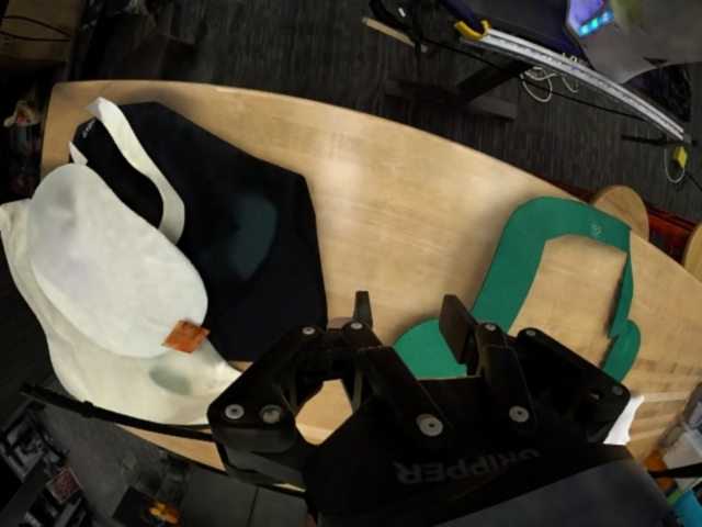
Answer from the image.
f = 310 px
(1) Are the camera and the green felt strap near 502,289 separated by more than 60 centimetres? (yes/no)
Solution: no
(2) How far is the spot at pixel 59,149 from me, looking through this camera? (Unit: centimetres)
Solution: 26.9 centimetres
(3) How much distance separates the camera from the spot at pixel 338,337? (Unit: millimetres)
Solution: 119 millimetres
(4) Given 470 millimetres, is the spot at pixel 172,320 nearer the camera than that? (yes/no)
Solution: yes
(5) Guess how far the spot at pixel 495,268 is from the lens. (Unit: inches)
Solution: 10.4 inches
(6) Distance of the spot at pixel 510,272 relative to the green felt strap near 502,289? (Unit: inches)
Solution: 0.7 inches
